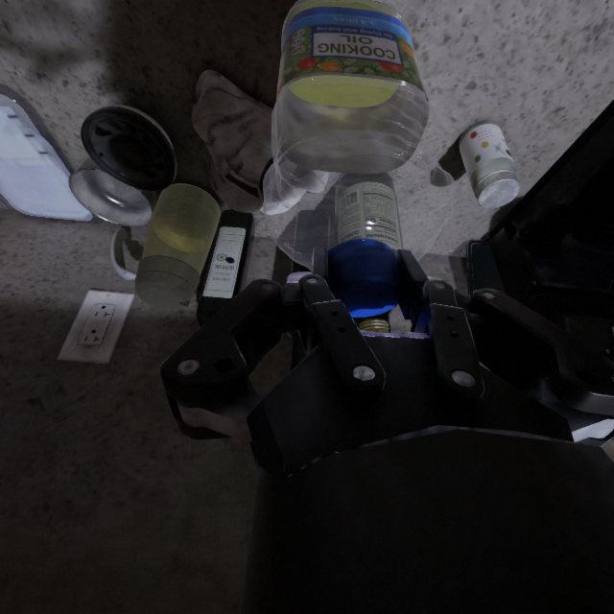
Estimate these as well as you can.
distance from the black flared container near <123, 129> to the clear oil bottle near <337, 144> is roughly 12.0 inches
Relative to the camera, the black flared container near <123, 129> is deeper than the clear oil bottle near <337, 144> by 6.9 inches.
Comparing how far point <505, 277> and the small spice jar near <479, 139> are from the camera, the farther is point <505, 277>.
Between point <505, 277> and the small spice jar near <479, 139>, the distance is 8.9 inches.
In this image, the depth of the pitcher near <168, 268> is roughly 15.6 inches.
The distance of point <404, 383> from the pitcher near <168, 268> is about 15.1 inches.
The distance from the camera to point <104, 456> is 14.6 inches.
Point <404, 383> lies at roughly 3.3 inches from the camera.
